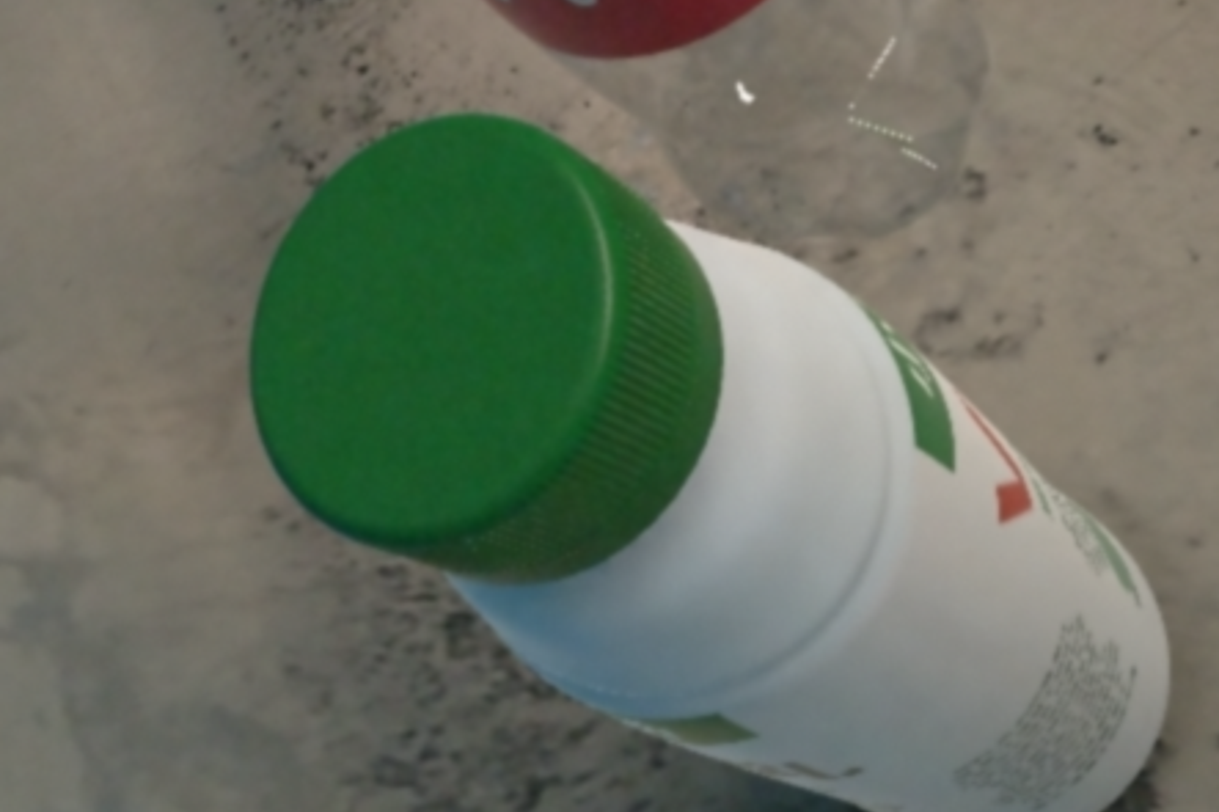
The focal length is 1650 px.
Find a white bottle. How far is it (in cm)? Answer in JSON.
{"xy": [810, 554], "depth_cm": 16.1}
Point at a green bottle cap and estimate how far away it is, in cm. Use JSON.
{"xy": [455, 394], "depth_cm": 13.8}
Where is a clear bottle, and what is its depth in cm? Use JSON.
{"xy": [793, 78], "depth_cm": 27.2}
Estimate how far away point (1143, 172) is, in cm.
31.6
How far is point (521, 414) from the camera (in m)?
0.134
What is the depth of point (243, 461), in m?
0.408
